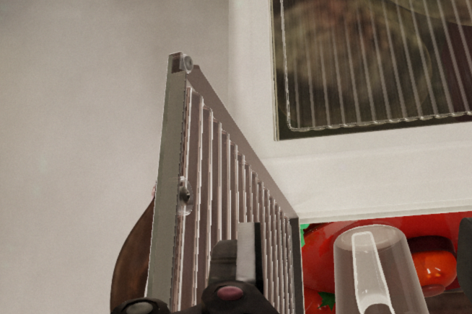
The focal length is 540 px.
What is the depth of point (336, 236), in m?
0.51
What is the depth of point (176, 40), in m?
0.96
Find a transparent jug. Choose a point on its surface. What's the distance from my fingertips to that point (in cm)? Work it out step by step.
Where the fingertips would meet: at (354, 246), depth ~ 16.5 cm
Transparent jug: at (387, 266), depth ~ 45.4 cm
Ahead = object depth - fingertip depth = 45.4 - 16.5 = 28.9 cm
Right of the fingertips ~ 8.2 cm
Down from the fingertips ~ 6.8 cm
Straight-line distance = sqrt(ahead**2 + right**2 + down**2) = sqrt(28.9**2 + 8.2**2 + 6.8**2) = 30.8 cm
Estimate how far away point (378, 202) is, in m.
0.38
